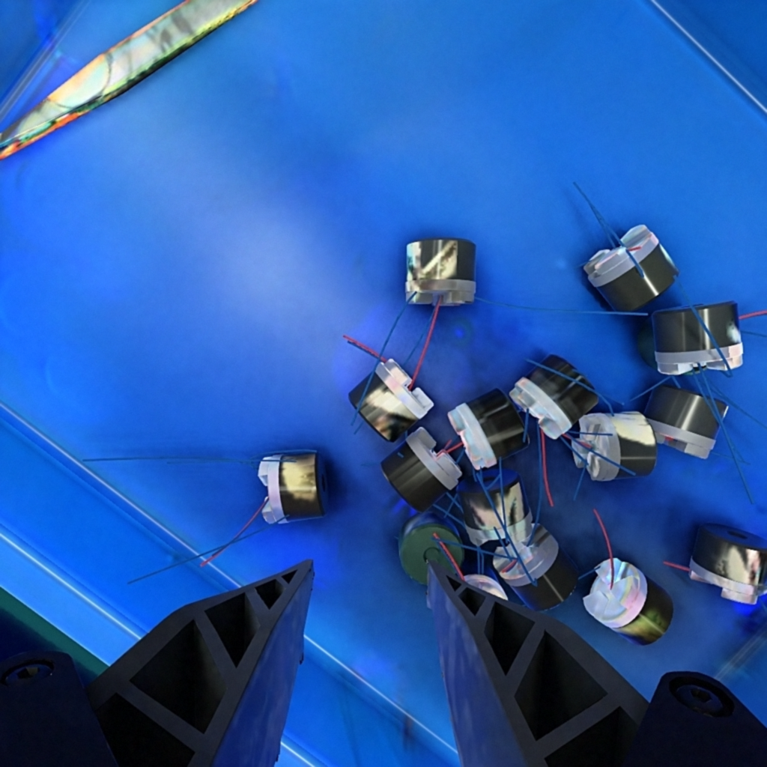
### Up or down, in the image from the gripper's camera, to point the fingers at the spot at pixel (11, 97)?
A) down B) up
B

### If we only count the gripper's forward direction, how far is the buzzer at pixel (685, 341) from the fingertips?
1.4cm.

### sideways offset the buzzer at pixel (685, 341) vs gripper
A) right by 8.1cm B) left by 8.1cm
A

### Homework: in the wrist camera image, how far above or below the gripper axis is the long shiny strip?
A) up by 13.3cm B) down by 13.3cm
A

### In your own frame, how far and which ways do you need to move to touch the spot at pixel (654, 662)?
A) left by 9.5cm, then up by 4.8cm, then forward by 4.3cm B) right by 9.5cm, then down by 4.8cm, then forward by 4.3cm C) left by 9.5cm, then down by 4.8cm, then forward by 4.3cm D) right by 9.5cm, then up by 4.8cm, then forward by 4.3cm
B

### Does the end effector need a leftward or rightward shift to align with the long shiny strip?
A) right B) left
B

### The spot at pixel (370, 290): nearer than 6cm to the end effector's fingertips?
A) Yes B) No
B

### If we only count the gripper's forward direction, how far is the long shiny strip from the fingertips?
A) 3.7cm B) 6.5cm
A

